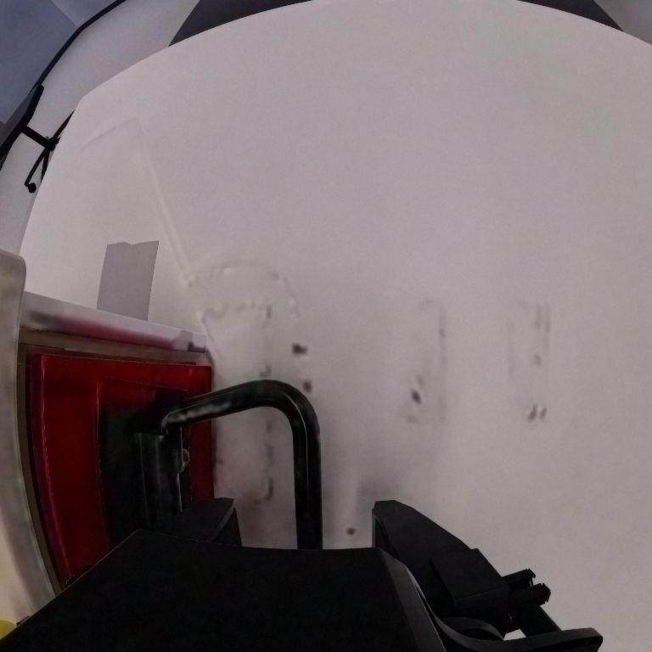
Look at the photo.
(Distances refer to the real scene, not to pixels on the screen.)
the spot at pixel x=601, y=149 distance from the spot at pixel x=568, y=422:
6.0 in
camera depth of the spot at pixel x=568, y=422:
4.1 in
depth at the spot at pixel x=626, y=242:
4.2 in
